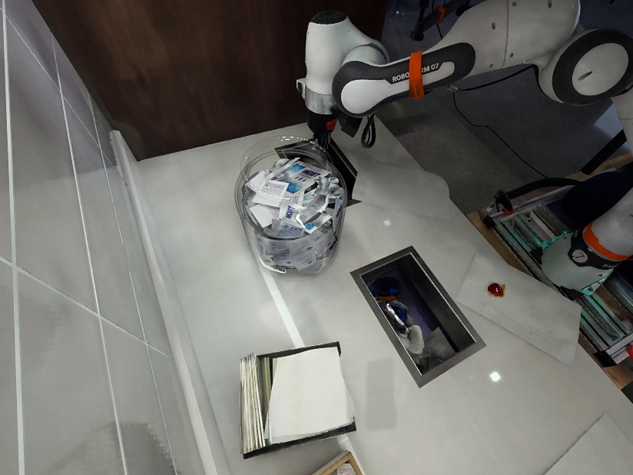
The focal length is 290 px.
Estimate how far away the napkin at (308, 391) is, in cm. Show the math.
True size ≈ 12.0 cm
Edge pixels: (269, 401), (344, 383)
Size in pixels = √((344 − 269)² + (401 − 383)²) = 77 px
Distance = focal length × true size / size in pixels = 290 × 12.0 / 77 = 45.2 cm
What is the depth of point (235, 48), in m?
0.710
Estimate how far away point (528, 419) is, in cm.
58.3
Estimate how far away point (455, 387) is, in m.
0.599
